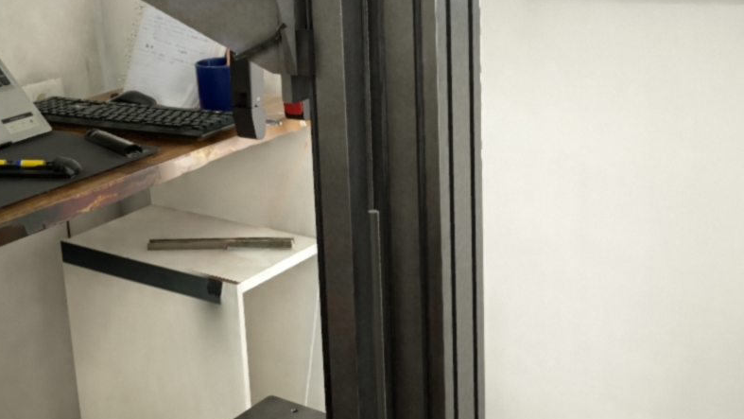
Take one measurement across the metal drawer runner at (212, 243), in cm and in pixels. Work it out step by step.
Actual size ≈ 26.1 cm
Opposite edges: (147, 245), (294, 242)
Size in pixels = √((294 - 147)² + (245 - 242)²) = 147 px
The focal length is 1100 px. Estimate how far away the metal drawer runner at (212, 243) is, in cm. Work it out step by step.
Depth = focal length × actual size / size in pixels = 1100 × 26.1 / 147 = 195.3 cm
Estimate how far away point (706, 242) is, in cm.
153.9
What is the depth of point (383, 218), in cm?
104.7
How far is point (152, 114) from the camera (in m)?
1.80
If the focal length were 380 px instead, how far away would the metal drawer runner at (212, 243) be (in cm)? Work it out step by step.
Depth = focal length × actual size / size in pixels = 380 × 26.1 / 147 = 67.5 cm
